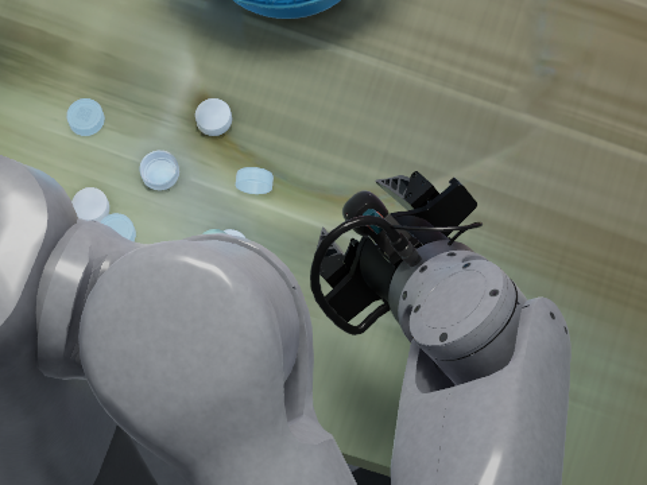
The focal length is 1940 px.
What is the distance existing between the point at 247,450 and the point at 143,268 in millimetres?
118

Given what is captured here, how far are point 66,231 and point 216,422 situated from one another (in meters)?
0.148

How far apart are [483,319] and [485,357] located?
29mm

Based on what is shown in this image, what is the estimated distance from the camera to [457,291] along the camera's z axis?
1319 millimetres

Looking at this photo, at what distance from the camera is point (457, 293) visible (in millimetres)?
1318

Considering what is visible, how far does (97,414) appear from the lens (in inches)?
55.75

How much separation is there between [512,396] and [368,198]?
0.229 m

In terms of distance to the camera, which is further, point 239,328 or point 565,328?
point 565,328

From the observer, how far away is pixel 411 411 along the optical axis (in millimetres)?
1291

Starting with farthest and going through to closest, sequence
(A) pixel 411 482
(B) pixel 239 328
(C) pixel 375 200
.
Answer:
(C) pixel 375 200
(A) pixel 411 482
(B) pixel 239 328

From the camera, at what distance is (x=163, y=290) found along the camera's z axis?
42.72 inches

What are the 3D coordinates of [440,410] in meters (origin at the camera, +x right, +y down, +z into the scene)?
(0.076, 0.110, 1.273)

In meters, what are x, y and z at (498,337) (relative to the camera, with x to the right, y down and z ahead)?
(0.117, 0.063, 1.296)

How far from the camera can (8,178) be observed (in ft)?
3.703

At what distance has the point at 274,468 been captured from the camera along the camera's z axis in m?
1.098

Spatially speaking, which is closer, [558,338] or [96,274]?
[96,274]

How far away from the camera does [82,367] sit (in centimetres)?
111.1

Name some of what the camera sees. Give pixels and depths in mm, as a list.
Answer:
- white bottle cap (213,116): 1745 mm
